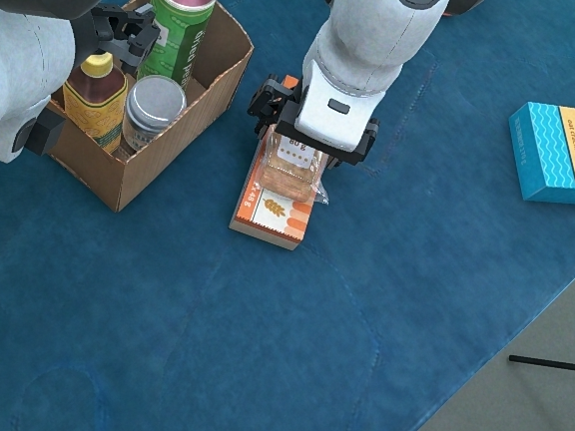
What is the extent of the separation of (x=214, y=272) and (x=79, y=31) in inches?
16.44

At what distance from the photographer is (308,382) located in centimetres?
85.5

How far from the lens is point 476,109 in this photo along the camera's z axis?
1.09m

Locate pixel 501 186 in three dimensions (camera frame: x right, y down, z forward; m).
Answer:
(0.308, -0.042, 1.048)

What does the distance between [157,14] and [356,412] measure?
0.51m

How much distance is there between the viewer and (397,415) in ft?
2.86

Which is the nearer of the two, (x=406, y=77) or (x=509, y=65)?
(x=406, y=77)

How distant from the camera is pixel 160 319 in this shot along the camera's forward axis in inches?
32.69

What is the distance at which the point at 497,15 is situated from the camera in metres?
1.18

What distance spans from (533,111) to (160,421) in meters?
0.67

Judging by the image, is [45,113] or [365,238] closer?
[45,113]

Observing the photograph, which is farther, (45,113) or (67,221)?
(67,221)

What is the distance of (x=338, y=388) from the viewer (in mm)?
863

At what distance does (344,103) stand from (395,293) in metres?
0.33

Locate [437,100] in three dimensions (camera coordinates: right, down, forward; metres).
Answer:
(0.222, -0.171, 1.073)

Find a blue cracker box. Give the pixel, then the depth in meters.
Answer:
(552, 158), 1.026 meters

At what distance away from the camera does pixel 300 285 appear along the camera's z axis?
0.90m

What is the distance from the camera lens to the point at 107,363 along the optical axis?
2.607 feet
